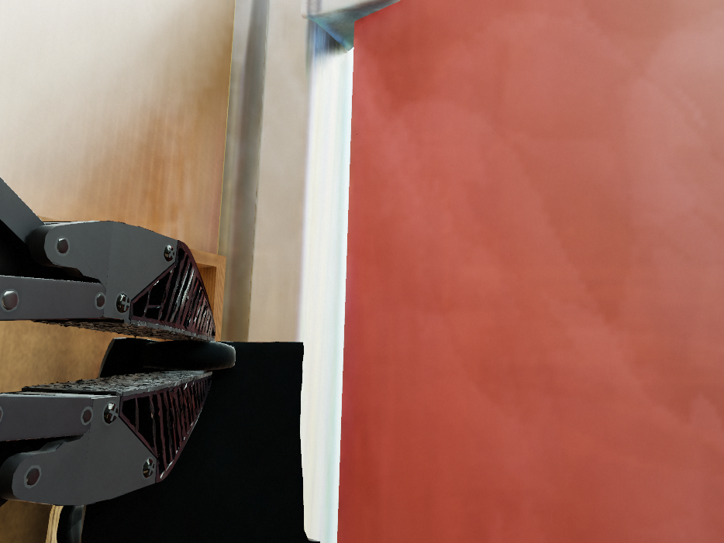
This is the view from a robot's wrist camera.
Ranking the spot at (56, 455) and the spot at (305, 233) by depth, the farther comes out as the spot at (305, 233).
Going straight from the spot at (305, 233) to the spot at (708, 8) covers 0.28 m.
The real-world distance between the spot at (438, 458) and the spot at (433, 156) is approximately 0.20 m.
